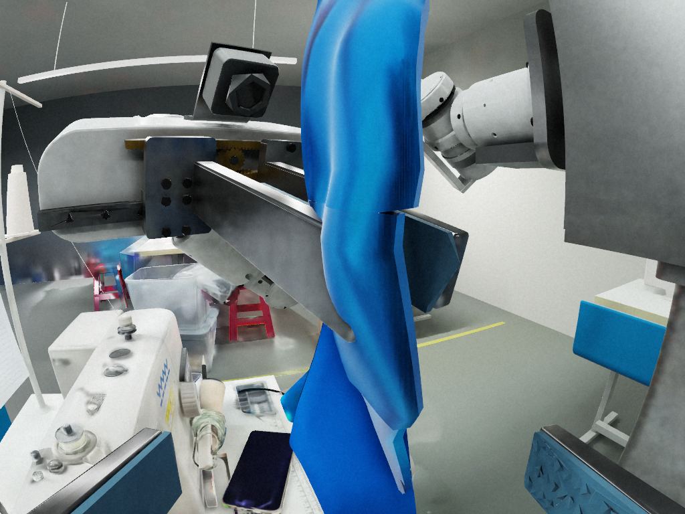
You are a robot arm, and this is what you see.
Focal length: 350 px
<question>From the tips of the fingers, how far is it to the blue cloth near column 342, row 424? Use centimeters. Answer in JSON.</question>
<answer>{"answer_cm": 1.7}</answer>
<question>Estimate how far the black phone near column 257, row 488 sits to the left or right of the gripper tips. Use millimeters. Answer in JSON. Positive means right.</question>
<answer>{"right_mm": -110}</answer>
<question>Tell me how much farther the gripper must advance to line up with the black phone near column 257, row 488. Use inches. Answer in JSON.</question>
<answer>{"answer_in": 11.9}</answer>
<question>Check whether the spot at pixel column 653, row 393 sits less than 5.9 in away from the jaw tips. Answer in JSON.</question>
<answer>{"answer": false}</answer>
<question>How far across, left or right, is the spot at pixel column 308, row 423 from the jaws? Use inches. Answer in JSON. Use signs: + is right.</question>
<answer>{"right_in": -0.5}</answer>
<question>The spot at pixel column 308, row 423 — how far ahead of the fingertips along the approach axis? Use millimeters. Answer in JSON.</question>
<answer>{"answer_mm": 13}</answer>
